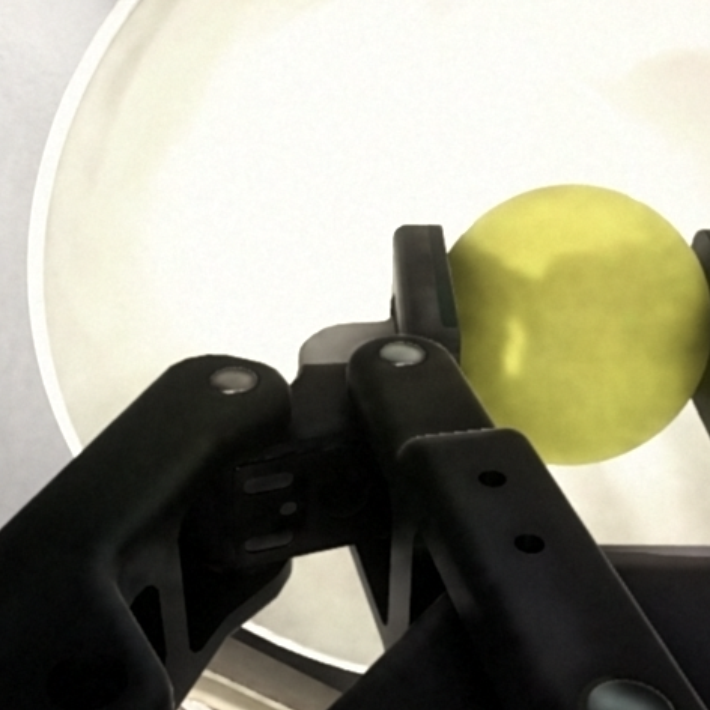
Q: How far away does the spot at pixel [695, 686] sit from the point where this was shot? (in cm)
A: 8.5 cm
Q: In terms of depth, which comes first from the camera: the spot at pixel [503, 381] or the spot at pixel [8, 581]?
A: the spot at pixel [8, 581]
Q: Camera distance of the spot at pixel [179, 467]? (in cm)
A: 10.6 cm
Q: Find which of the spot at pixel [468, 461] and the spot at pixel [364, 87] lies farther from the camera.
A: the spot at pixel [364, 87]
